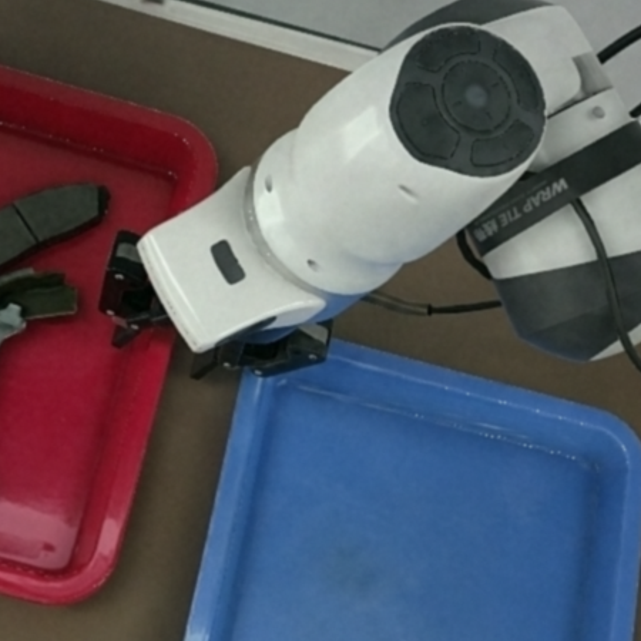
The 3D distance between pixel <557, 506> and the blue tray @ <429, 573> comes to 9.9 cm.
Judging by eye, the blue tray @ <429, 573> is 96.5 cm from the camera.
Measured from the camera, pixel <557, 506> is 100.3 cm away.
Pixel <301, 194> appears at a camera distance of 72.1 cm.
Ranking pixel <170, 594> and pixel <104, 13> by depth, the farther comes out as pixel <104, 13>.
